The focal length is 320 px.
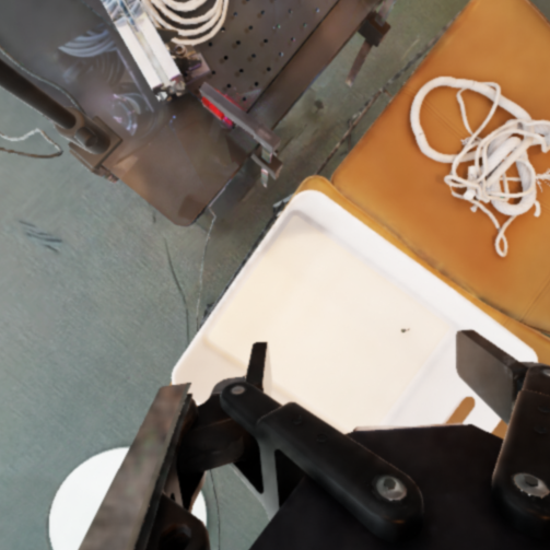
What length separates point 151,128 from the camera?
422mm

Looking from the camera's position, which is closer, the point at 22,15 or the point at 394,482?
the point at 394,482

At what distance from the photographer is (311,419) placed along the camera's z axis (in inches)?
3.31

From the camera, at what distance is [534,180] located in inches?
21.25

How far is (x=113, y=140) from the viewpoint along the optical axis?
41.3 cm

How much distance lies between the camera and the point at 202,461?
10.3cm

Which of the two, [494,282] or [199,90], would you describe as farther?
[494,282]

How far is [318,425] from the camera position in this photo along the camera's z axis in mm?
81

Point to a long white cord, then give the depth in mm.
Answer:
[487,198], 526 mm

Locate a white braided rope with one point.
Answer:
[424, 89]

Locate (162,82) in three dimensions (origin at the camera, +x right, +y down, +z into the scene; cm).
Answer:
(-13.1, -22.4, 37.4)

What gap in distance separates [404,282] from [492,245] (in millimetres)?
195

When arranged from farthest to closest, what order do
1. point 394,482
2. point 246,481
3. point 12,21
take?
point 12,21 > point 246,481 > point 394,482

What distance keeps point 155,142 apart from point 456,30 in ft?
1.755

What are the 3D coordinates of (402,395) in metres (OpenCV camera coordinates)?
(0.224, 0.210, 0.570)

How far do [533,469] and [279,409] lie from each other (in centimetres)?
5.6

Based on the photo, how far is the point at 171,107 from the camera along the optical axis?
1.382 ft

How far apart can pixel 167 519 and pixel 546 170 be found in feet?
2.492

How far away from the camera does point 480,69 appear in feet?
1.781
